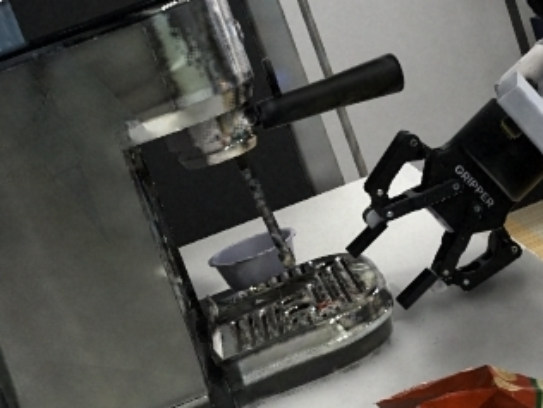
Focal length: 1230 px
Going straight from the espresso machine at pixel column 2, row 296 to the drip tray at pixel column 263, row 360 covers 190 millimetres.
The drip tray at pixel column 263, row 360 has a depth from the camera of 913 millimetres.
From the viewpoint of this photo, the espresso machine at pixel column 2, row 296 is 890 millimetres away.
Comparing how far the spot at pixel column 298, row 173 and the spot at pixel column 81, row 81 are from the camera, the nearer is the spot at pixel column 81, row 81.
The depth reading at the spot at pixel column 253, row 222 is 1561 millimetres.
